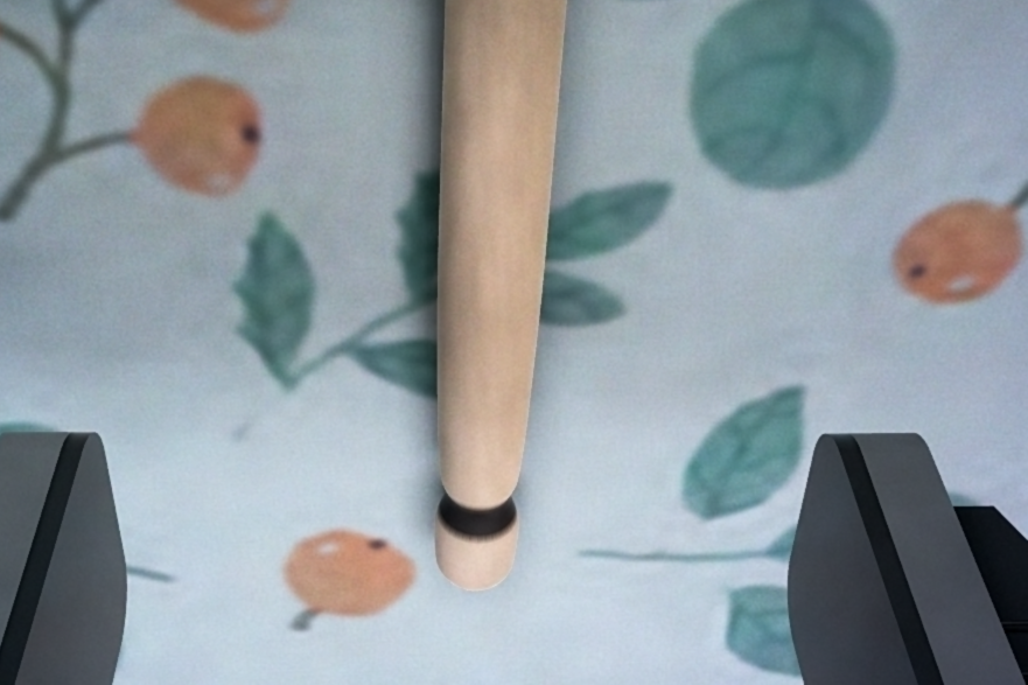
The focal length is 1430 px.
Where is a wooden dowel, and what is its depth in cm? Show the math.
Position in the image: (501, 182)
Edges: (439, 187), (550, 190)
Size in the image = sqrt((550 - 439)^2 + (190 - 187)^2) = 111 px
True size: about 1.6 cm
Distance = focal length * true size / size in the image = 1430 * 1.6 / 111 = 20.6 cm
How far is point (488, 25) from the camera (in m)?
0.190
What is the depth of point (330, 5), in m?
0.205
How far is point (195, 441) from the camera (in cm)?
25.6
